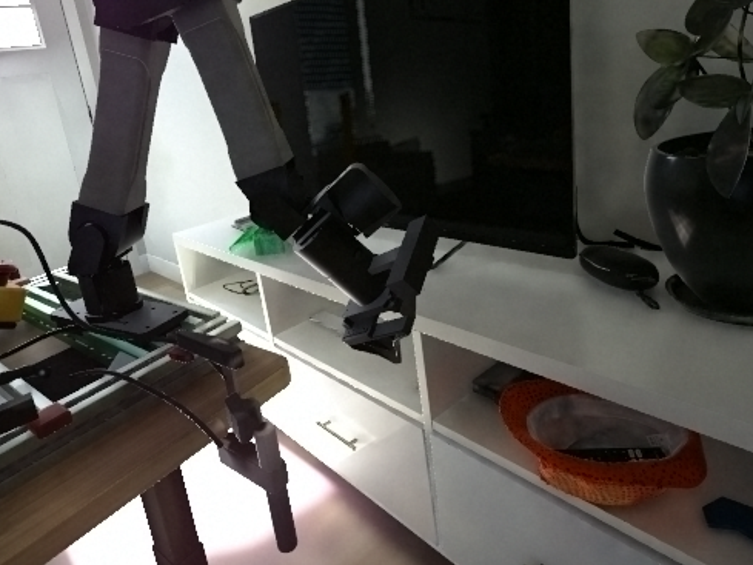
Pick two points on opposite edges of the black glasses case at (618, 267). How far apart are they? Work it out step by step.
Real span ≈ 13.5 cm
Endpoints: (583, 249), (654, 286)
Span in the image = √((654 − 583)² + (286 − 249)²) = 80 px
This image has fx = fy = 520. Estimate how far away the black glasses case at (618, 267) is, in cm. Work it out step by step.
Distance from the camera = focal length × real span ÷ span in the image = 520 × 13.5 ÷ 80 = 87.8 cm
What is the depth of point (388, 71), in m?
1.147
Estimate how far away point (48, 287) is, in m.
0.860
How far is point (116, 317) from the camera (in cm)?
62.4
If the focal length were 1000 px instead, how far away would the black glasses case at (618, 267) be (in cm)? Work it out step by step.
Distance from the camera = focal length × real span ÷ span in the image = 1000 × 13.5 ÷ 80 = 168.8 cm
